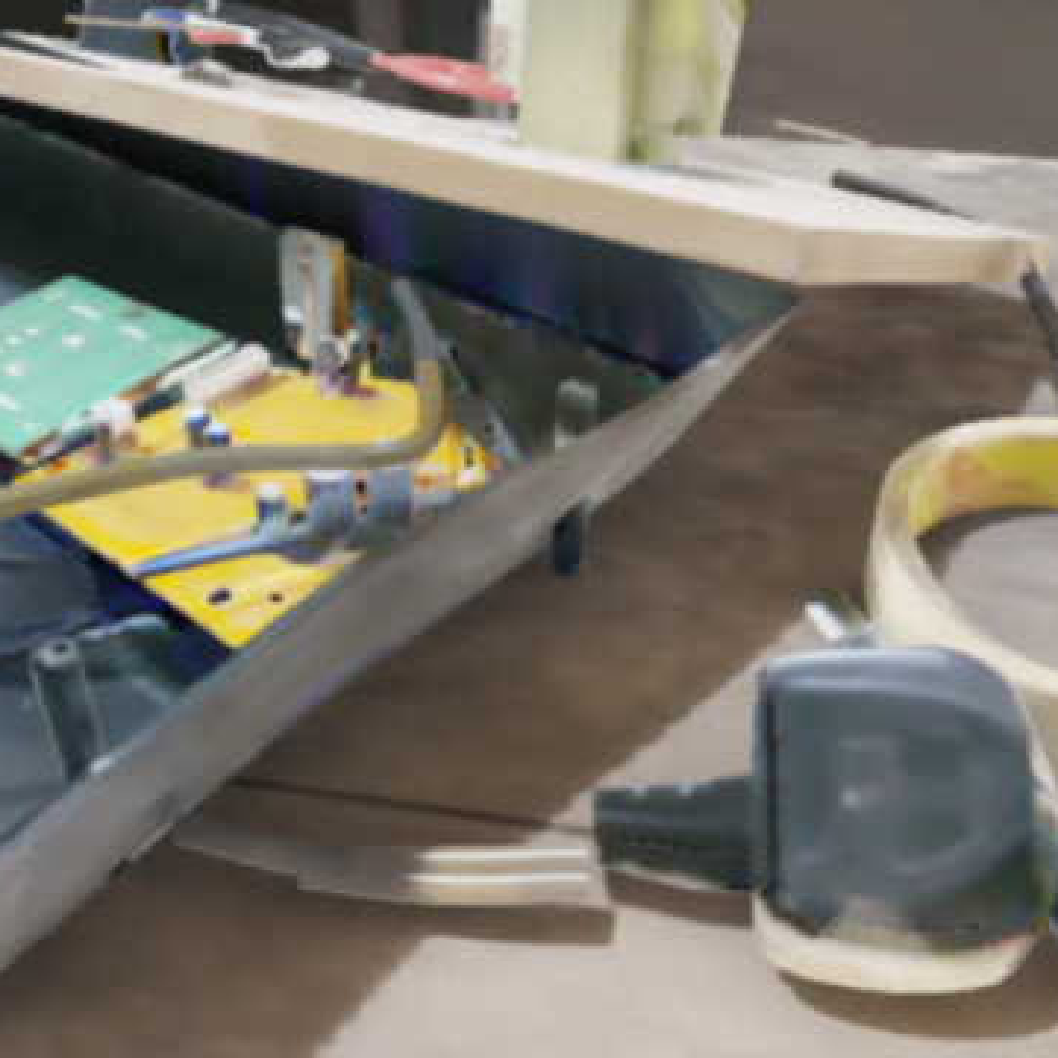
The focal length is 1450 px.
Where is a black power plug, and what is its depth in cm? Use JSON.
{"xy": [877, 818], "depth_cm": 23.3}
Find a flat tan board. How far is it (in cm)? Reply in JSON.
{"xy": [571, 139], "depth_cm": 35.0}
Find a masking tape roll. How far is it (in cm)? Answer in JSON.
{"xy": [936, 489], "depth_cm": 31.6}
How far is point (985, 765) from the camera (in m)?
0.237
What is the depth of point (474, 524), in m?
0.246
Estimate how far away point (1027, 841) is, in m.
0.228
